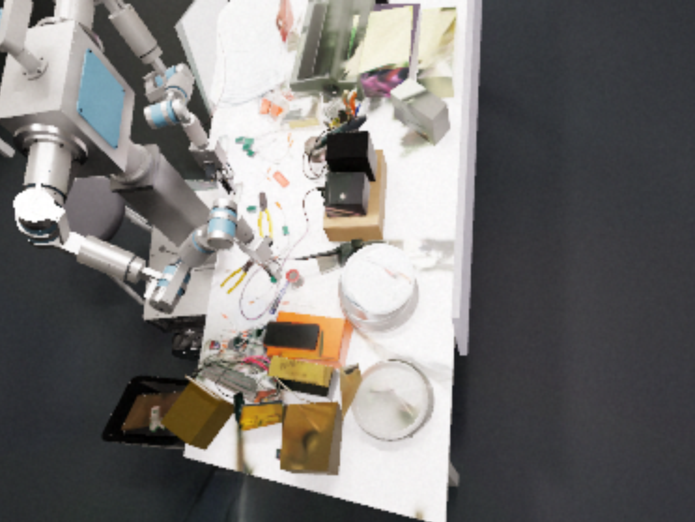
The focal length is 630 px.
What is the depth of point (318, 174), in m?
2.024
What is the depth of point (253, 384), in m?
1.839
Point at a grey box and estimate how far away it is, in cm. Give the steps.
Position in the image: (413, 107)
Opposite edges: (392, 90), (449, 130)
Size in pixels = √((449 − 392)² + (130 − 90)²) = 70 px
Real size ≈ 21.5 cm
Depth = focal length × real size ÷ size in pixels = 630 × 21.5 ÷ 70 = 193.5 cm
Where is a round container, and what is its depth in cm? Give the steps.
Position in the image: (382, 274)
Opposite edges: (342, 278), (414, 278)
Size in pixels = 414 − 342 = 72 px
Real size ≈ 20.9 cm
Depth = focal length × real size ÷ size in pixels = 630 × 20.9 ÷ 72 = 182.9 cm
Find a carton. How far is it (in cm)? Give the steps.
Position in the image: (312, 455)
Opposite edges: (282, 408), (343, 422)
Size in pixels = √((343 − 282)² + (422 − 408)²) = 63 px
Real size ≈ 17.0 cm
Depth = focal length × real size ÷ size in pixels = 630 × 17.0 ÷ 63 = 170.0 cm
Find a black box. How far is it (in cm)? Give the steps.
Position in the image: (344, 156)
Opposite edges: (325, 155), (375, 155)
Size in pixels = 375 − 325 = 50 px
Real size ≈ 14.5 cm
Depth = focal length × real size ÷ size in pixels = 630 × 14.5 ÷ 50 = 182.7 cm
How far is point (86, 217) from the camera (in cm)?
250.1
